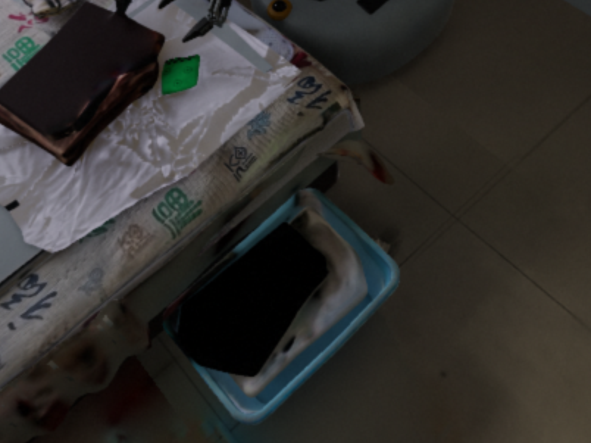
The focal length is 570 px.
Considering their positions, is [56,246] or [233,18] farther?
[233,18]

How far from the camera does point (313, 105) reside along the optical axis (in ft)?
4.072

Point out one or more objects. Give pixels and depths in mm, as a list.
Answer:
- brown folded garment (147, 80): 1261 mm
- white laundry (347, 268): 1301 mm

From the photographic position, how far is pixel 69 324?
1137mm

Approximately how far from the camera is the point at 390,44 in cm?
156.3

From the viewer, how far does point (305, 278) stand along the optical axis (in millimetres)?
1280

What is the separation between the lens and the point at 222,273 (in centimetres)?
131.2

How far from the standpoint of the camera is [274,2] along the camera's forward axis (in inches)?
62.24

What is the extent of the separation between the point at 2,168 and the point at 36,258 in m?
0.237

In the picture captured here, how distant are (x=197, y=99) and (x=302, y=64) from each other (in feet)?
0.809

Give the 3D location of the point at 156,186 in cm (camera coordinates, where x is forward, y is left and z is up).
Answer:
(118.4, 28.9, 7.3)

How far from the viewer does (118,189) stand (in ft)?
3.912

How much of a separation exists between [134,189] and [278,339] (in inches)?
17.20

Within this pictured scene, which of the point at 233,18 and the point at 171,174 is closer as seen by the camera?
the point at 171,174

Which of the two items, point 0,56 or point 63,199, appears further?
point 0,56

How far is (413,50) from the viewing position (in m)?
1.664

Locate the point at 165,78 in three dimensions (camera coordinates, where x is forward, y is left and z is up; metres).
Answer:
(1.282, 0.294, 0.322)

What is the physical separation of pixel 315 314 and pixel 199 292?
0.266 meters
